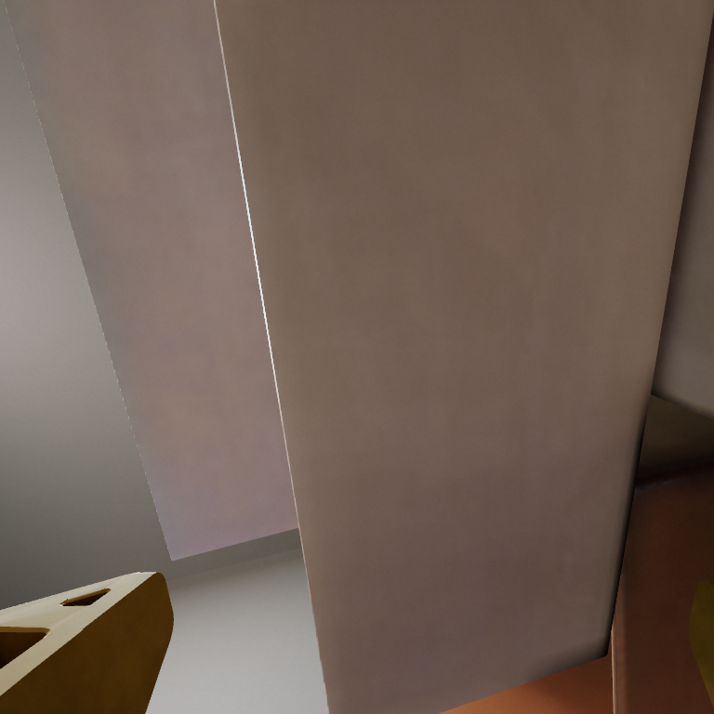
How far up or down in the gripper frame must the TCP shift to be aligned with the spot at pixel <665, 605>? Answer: Down 0.113 m.
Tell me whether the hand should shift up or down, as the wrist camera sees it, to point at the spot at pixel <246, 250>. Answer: Up.
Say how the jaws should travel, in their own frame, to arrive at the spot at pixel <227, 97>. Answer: Left 0.061 m, up 0.094 m and forward 0.096 m.
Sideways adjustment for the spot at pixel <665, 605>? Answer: Right 0.112 m.
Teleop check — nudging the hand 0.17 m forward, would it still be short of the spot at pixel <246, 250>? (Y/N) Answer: N.
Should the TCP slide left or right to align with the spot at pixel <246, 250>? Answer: Left.
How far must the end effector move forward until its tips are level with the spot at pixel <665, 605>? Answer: 0.105 m.
